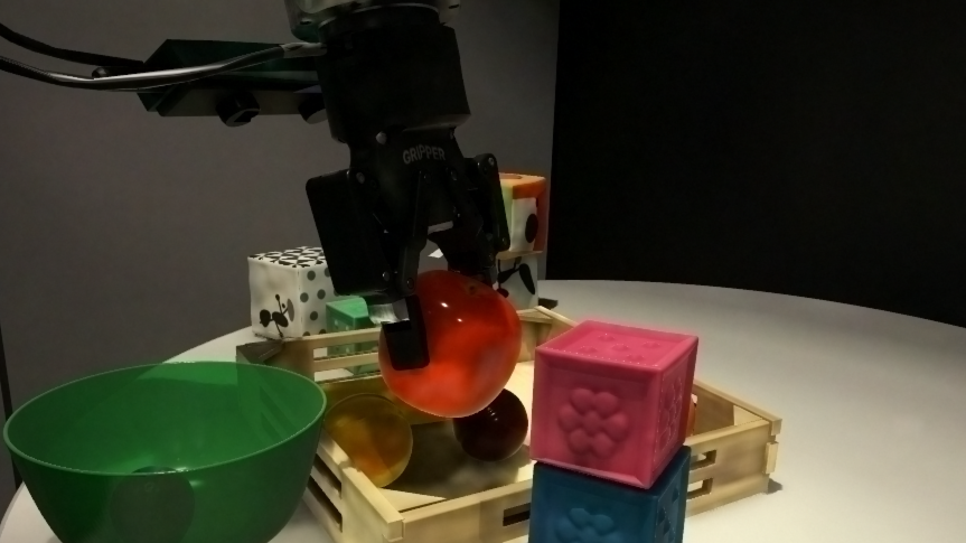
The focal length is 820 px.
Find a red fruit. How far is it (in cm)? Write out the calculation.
Pixel: (474, 373)
Edge pixels: (410, 405), (489, 286)
Span in the image = sqrt((489 - 410)**2 + (405 - 286)**2) = 143 px
True span ~ 7.8 cm
Depth = focal length * true span / span in the image = 820 * 7.8 / 143 = 44.7 cm
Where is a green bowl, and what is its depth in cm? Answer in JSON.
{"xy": [232, 422], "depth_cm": 50.9}
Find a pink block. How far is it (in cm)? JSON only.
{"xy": [611, 422], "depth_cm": 32.7}
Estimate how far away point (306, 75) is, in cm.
45.0
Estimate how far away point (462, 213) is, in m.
0.46
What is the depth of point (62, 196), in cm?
123.1
